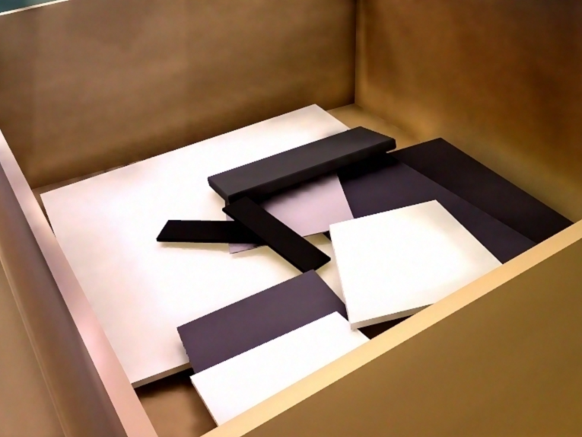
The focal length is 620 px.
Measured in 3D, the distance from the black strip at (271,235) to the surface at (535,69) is 0.107 m.
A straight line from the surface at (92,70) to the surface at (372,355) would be 0.199 m long.
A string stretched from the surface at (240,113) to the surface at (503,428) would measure 0.206 m.
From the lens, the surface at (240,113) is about 0.286 m away.
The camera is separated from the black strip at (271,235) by 0.189 m.
